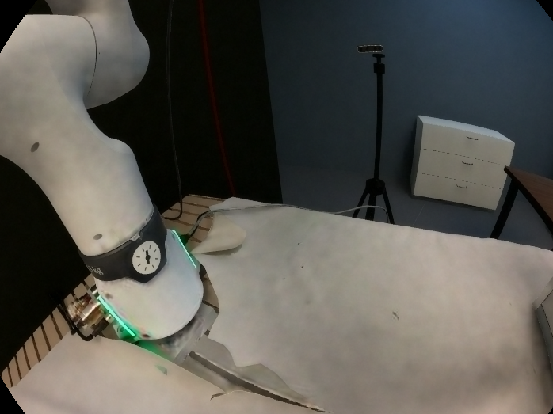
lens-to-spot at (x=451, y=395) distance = 5 inches
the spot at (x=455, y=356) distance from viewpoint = 7 inches
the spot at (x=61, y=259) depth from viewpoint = 13 inches
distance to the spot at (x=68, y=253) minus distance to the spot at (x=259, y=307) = 2 inches
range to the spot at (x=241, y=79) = 32 inches
